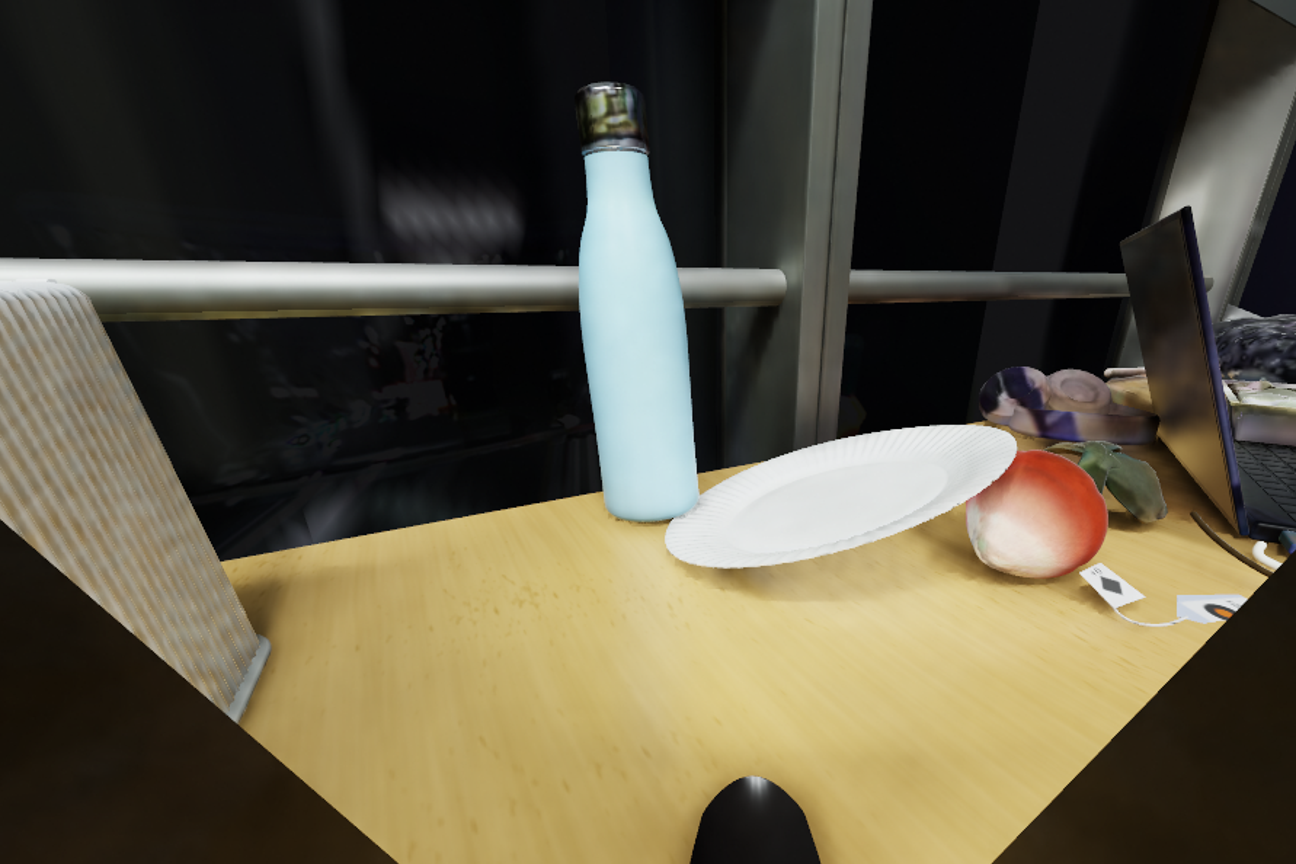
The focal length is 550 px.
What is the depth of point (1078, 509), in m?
0.291
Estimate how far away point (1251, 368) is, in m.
0.785
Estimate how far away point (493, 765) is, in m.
0.197
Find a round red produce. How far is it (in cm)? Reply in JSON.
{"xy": [1017, 527], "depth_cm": 29.2}
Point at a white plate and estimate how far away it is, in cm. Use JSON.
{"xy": [889, 482], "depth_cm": 36.6}
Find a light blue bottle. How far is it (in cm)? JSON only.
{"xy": [646, 351], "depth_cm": 34.2}
